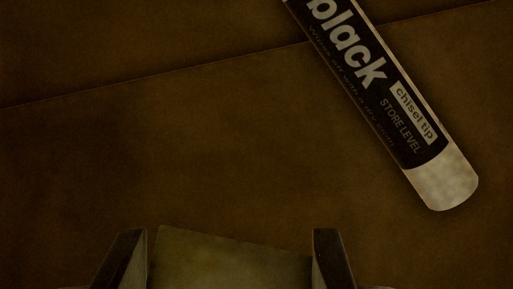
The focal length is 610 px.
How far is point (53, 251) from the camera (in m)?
0.223
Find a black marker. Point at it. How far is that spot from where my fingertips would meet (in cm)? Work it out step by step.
Where the fingertips would meet: at (230, 257), depth ≈ 16.4 cm
Black marker: at (419, 124), depth ≈ 18.2 cm
Ahead = object depth − fingertip depth = 18.2 − 16.4 = 1.8 cm
Right of the fingertips ≈ 5.6 cm
Down from the fingertips ≈ -3.6 cm
Distance = √(ahead² + right² + down²) = √(1.8² + 5.6² + (-3.6)²) = 6.9 cm
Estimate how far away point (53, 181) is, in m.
0.214
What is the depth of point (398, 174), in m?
0.205
